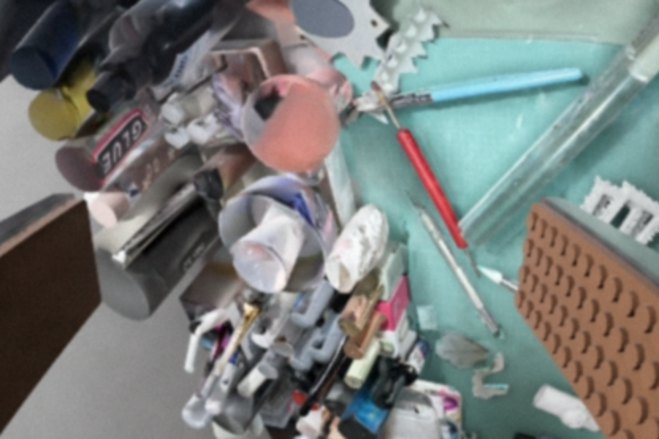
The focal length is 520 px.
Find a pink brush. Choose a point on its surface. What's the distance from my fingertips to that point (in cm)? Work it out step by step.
Where the fingertips would meet: at (306, 228), depth ~ 10.0 cm
Pink brush: at (287, 130), depth ~ 24.1 cm
Ahead = object depth - fingertip depth = 24.1 - 10.0 = 14.1 cm
Right of the fingertips ~ -0.7 cm
Down from the fingertips ~ -6.5 cm
Distance = sqrt(ahead**2 + right**2 + down**2) = sqrt(14.1**2 + (-0.7)**2 + (-6.5)**2) = 15.5 cm
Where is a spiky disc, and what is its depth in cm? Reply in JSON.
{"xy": [325, 7], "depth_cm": 26.7}
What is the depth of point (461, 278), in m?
0.364
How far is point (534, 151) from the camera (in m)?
0.262
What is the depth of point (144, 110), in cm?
32.3
